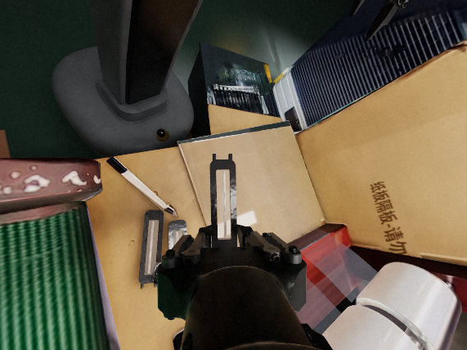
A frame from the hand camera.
In the tool frame, the up-or-down offset from the tool line to the white cylinder at (419, 293) is 11.7 cm down.
The tan rectangular panel at (265, 161) is located 27.6 cm from the end effector's fingertips.
The lateral move that lines the hand up with the white cylinder at (419, 293) is 30.2 cm to the right.
The white cylinder at (419, 293) has a depth from the camera of 26.9 cm.
